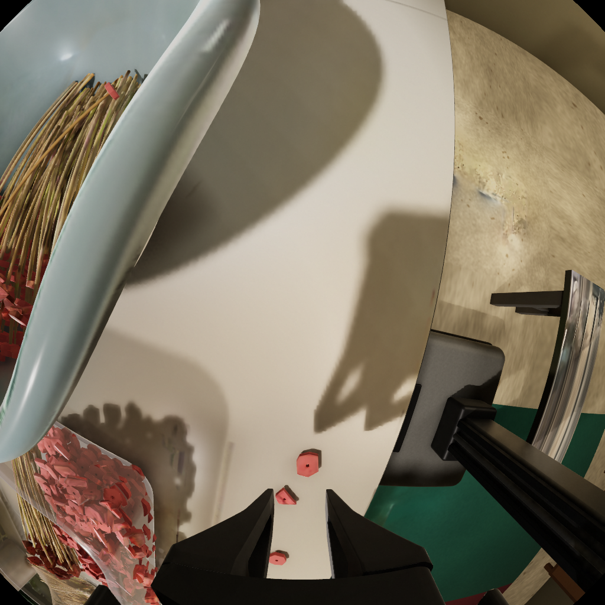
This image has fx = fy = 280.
how far forward along the gripper's pointing direction is the long thin stick at 103,123 relative to the finger tips
Use a full sentence. Answer: Along the tool axis, the long thin stick at 103,123 sits beyond the tool tip by 0.9 centimetres.
Homework: in the wrist camera image, how far above or below the gripper axis is the long thin stick at 103,123? Use a full sentence. Answer: In the gripper frame, the vertical correction needed to align with the long thin stick at 103,123 is 21.8 centimetres up.
Going 5 centimetres along the direction the fingers point: short of pixel 329,397 still? Answer: No.
Would the gripper have to move left or right to meet the long thin stick at 103,123? Use a full sentence. Answer: From the hand's current position, the long thin stick at 103,123 is to the left.
